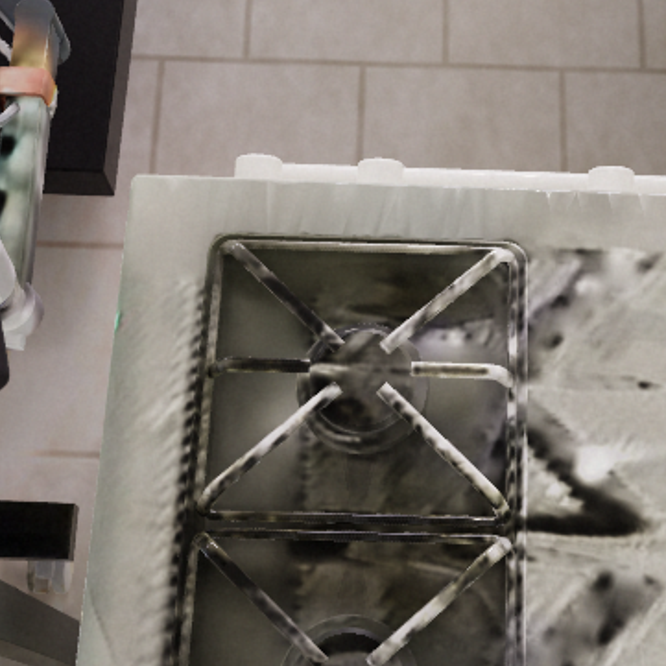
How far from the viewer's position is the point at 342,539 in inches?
38.49

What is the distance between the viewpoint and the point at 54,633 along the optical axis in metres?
1.511

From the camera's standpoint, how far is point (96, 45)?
189.2 cm

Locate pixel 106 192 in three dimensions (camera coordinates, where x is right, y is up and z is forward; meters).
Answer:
(-0.309, 0.192, 1.907)

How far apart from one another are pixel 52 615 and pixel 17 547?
295mm

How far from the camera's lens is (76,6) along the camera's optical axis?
6.269 feet

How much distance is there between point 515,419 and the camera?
0.999 m

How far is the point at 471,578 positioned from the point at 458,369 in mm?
145

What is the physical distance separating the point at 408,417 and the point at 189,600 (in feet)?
0.639

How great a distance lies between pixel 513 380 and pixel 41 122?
403 mm

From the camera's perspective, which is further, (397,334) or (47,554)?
(47,554)

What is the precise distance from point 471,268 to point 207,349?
20.1 centimetres

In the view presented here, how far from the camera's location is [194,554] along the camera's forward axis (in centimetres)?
97.7

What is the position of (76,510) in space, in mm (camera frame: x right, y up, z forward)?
(-326, -225, 1808)

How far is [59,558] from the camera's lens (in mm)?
1774

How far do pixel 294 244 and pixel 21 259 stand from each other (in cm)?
33.0

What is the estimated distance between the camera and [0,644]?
1357mm

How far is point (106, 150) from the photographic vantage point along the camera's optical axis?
1.849m

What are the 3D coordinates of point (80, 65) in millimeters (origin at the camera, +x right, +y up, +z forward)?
(-341, 362, 1884)
